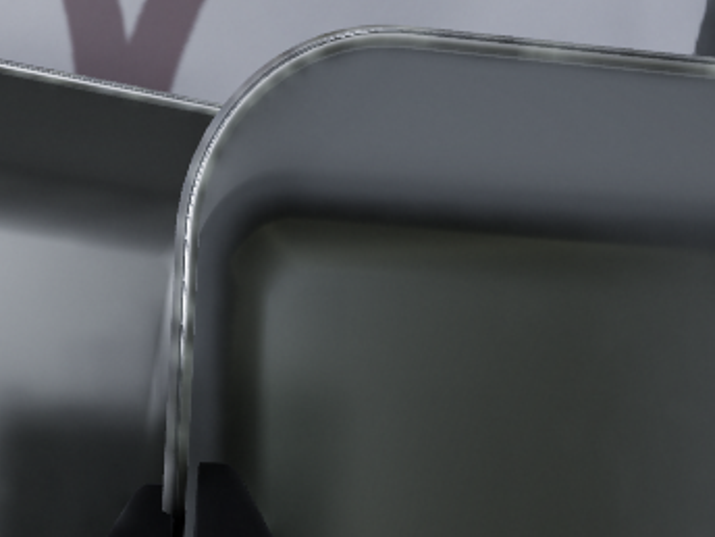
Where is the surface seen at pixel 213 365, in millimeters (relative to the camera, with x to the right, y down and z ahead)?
(-17, 11, 147)

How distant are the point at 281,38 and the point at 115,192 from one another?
4.3 cm

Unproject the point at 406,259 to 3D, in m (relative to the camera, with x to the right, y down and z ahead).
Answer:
(0.006, -0.001, 0.157)

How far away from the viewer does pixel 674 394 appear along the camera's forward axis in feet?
0.557

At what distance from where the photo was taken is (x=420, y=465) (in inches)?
6.21

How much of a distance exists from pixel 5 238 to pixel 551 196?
10.1 cm

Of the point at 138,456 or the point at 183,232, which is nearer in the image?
the point at 183,232

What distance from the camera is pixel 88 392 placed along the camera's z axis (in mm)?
219

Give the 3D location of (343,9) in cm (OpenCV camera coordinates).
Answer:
(-0.3, -4.8, 23.7)

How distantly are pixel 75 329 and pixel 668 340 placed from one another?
101 millimetres

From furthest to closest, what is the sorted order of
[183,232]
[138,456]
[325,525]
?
[138,456]
[325,525]
[183,232]

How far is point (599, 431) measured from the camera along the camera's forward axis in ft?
0.545

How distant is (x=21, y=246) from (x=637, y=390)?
0.348 ft

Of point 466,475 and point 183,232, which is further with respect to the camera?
point 466,475

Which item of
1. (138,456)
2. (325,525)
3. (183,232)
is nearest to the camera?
(183,232)

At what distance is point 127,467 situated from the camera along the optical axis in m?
0.222

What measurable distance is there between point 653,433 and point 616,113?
0.053m

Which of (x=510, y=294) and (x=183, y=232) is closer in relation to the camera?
(x=183, y=232)

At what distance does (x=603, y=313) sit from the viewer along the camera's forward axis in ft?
0.547

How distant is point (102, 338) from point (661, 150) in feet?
0.366

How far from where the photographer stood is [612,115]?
13.3 cm

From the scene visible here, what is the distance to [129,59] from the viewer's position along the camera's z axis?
22.3 cm

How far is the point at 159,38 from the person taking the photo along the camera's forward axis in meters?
0.225
